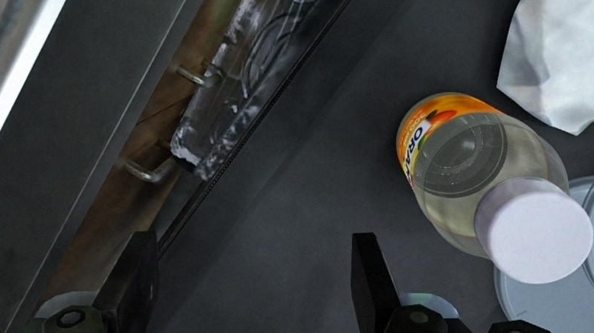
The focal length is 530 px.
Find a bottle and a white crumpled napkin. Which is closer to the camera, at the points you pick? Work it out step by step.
Bottle: at (475, 152), depth ~ 20.7 cm
White crumpled napkin: at (558, 32), depth ~ 27.8 cm
Compare the depths: 20.7 < 27.8
Closer: bottle
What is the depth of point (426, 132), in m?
0.25
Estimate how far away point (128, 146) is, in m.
0.48
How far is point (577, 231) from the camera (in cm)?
17.4
